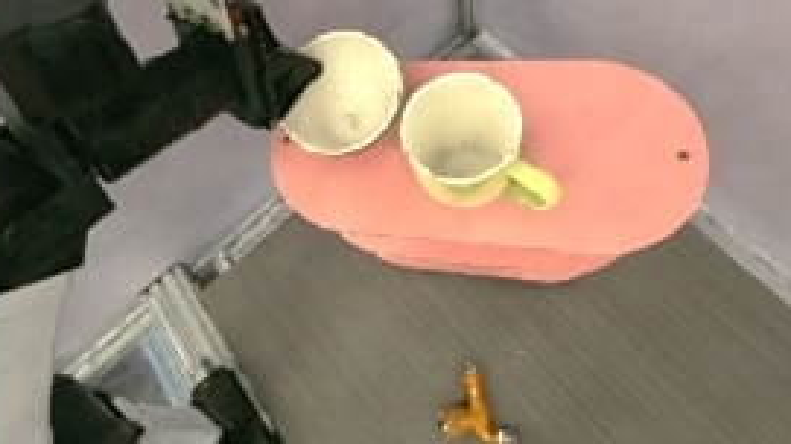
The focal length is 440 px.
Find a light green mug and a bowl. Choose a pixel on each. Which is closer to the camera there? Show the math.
Light green mug: pixel (450, 135), depth ≈ 40.2 cm
Bowl: pixel (357, 100), depth ≈ 44.8 cm
Compare the depths: 40.2 < 44.8
Answer: light green mug
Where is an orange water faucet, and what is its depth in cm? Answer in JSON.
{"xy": [477, 413], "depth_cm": 63.8}
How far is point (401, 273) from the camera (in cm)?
75.1
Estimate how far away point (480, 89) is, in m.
0.326
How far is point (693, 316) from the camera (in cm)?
64.2
